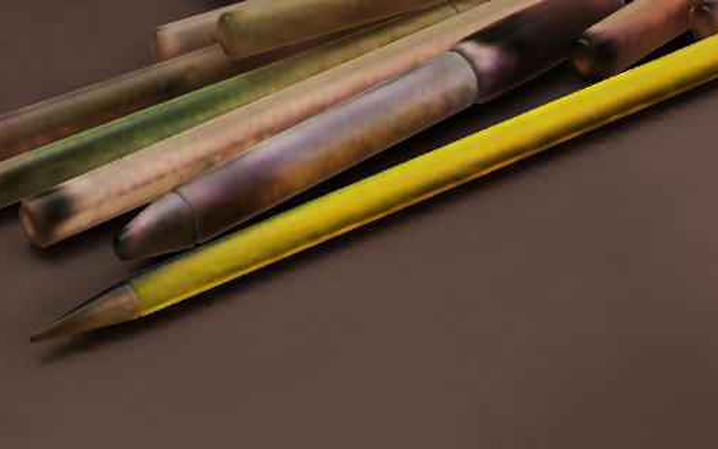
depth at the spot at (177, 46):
59.5 cm
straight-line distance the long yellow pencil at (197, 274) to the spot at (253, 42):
5.6 cm
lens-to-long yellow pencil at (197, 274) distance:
54.2 cm
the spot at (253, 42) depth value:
58.3 cm
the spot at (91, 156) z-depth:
57.2 cm
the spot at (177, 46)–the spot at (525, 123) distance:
6.6 cm
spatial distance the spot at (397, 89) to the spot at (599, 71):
3.4 cm
